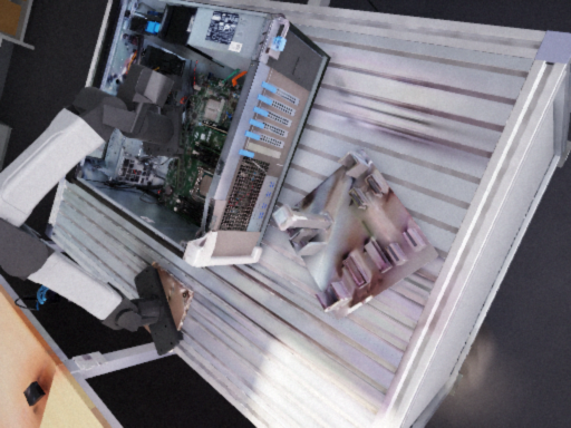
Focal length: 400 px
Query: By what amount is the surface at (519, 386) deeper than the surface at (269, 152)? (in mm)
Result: About 503 mm
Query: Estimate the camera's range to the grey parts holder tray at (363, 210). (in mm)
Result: About 683 mm
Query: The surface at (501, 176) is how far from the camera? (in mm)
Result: About 583 mm
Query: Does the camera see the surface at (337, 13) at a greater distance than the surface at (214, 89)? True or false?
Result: False
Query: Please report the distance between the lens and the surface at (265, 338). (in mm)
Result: About 783 mm
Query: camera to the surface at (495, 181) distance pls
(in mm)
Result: About 587 mm
